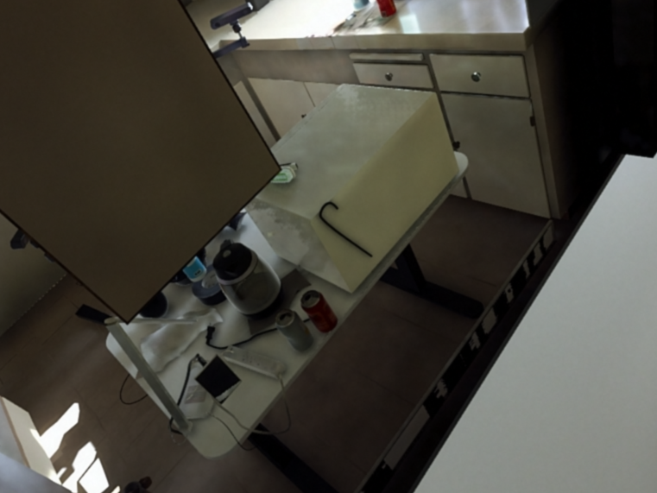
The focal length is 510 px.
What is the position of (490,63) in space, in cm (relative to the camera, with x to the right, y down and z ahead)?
(57.4, -65.1, 185.7)

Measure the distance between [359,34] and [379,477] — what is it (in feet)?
5.66

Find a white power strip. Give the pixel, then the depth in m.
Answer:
(251,363), 1.395 m

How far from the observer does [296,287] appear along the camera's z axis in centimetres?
157.4

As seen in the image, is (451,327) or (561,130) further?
(451,327)

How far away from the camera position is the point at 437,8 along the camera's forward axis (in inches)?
79.61

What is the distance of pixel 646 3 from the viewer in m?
1.90

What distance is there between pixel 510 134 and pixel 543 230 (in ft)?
1.39

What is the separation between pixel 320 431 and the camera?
206.8cm

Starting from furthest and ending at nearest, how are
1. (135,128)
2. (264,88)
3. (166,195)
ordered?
(264,88)
(166,195)
(135,128)

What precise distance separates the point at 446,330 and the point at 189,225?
143.8cm

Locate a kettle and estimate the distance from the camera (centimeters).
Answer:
[237, 272], 140.8 centimeters

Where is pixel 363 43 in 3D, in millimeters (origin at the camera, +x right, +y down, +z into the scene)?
(143, -855, 2174)

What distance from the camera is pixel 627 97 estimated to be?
87.33 inches

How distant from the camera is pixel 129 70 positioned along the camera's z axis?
2.787 feet

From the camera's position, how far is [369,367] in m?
2.19

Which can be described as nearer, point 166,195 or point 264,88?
point 166,195

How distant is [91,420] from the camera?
2629 millimetres

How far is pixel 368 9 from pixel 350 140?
3.867ft
